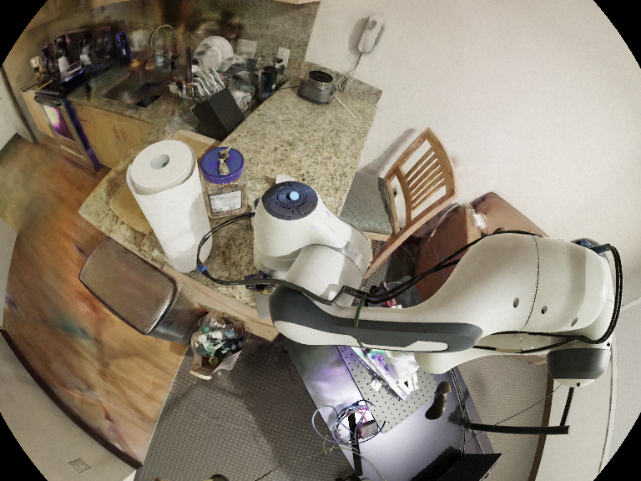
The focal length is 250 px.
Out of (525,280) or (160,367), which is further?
(160,367)

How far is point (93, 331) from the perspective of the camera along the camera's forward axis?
1105 millimetres

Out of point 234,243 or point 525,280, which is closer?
point 525,280

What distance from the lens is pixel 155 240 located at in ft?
1.979

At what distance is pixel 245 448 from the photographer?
107.7cm

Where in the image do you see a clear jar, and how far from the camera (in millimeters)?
[220,200], 618 millimeters

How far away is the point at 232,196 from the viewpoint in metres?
0.622

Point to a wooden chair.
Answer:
(376,195)

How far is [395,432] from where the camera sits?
0.706 m

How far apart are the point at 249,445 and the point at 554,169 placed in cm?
249.6

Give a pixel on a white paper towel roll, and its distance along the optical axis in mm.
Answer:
(152, 179), 376 mm

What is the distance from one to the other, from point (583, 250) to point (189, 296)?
123.7 cm

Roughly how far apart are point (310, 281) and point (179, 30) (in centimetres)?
179.9

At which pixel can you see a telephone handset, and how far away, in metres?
(372, 32), 0.844 metres

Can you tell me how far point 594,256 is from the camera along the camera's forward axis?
14.8 centimetres

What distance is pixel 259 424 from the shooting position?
46.32 inches

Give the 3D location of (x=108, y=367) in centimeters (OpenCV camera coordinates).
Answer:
(-135.5, 80.7, 104.4)

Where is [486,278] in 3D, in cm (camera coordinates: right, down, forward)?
(15.8, 3.6, 20.2)

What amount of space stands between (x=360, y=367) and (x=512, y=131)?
1410mm

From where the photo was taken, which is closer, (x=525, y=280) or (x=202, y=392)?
(x=525, y=280)

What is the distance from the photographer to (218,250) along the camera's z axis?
2.112ft
